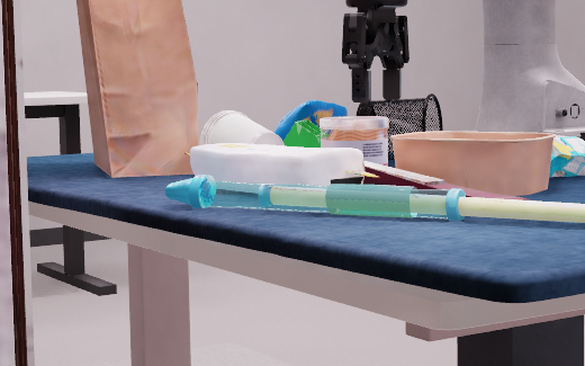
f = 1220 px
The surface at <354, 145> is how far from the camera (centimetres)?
Roughly 146.2 cm.

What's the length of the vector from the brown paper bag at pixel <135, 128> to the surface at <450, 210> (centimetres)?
Roughly 55.0 cm.

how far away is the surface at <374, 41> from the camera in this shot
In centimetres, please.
Roughly 144.6 cm.

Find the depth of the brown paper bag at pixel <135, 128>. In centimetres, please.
Roughly 147.6 cm.

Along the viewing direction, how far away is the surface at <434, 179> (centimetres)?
Roughly 120.8 cm.

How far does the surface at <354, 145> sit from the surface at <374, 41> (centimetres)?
Roughly 12.7 cm.

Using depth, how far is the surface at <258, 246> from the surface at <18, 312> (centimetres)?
Roughly 24.4 cm.

